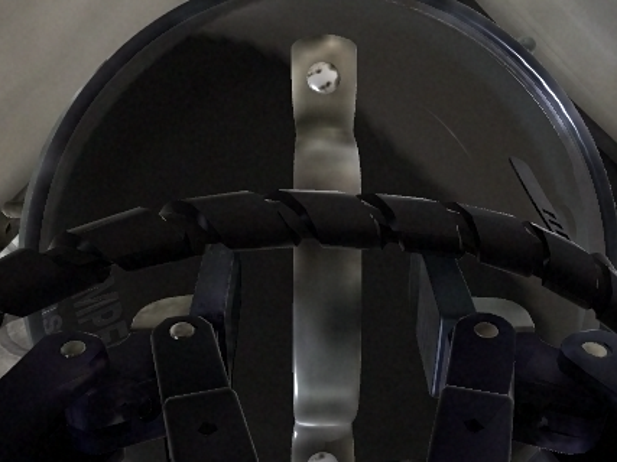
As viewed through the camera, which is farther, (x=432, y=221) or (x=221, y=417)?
(x=432, y=221)

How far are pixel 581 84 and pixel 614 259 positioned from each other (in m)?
0.152

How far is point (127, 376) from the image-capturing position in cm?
13.5

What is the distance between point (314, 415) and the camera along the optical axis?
176 mm

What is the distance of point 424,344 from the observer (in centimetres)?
16.5

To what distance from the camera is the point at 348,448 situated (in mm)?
200

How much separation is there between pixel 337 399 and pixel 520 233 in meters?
0.059

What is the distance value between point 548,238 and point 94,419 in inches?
3.59

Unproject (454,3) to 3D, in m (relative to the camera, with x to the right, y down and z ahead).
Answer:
(0.039, -0.061, 0.203)

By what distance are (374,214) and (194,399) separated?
4.6cm

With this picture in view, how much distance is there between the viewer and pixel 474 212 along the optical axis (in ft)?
0.465

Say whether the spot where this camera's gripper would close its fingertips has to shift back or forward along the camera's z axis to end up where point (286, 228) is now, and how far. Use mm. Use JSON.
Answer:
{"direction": "back", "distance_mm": 58}

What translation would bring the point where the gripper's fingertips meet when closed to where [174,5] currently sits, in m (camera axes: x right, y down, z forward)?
(-0.064, -0.107, 0.149)

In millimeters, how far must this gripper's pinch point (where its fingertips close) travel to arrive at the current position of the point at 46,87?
205

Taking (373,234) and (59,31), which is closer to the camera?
(373,234)

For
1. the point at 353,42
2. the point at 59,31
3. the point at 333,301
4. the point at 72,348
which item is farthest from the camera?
the point at 59,31

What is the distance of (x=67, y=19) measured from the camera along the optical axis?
0.331 m

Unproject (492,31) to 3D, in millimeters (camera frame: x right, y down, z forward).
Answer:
(50, -54, 204)

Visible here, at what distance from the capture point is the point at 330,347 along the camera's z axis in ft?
0.551

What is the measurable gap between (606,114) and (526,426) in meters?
0.233

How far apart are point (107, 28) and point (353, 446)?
22.4 centimetres

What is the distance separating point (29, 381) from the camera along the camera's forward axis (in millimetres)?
126

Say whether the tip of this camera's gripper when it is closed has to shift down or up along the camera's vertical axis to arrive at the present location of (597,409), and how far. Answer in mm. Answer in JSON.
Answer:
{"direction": "down", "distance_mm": 25}

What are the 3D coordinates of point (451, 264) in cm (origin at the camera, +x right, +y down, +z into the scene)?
(3.1, 0.7, 16.3)

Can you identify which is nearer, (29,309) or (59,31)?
(29,309)

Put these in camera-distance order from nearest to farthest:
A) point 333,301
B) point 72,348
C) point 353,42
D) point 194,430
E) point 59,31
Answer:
point 194,430, point 72,348, point 333,301, point 353,42, point 59,31

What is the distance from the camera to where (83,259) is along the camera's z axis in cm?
11.9
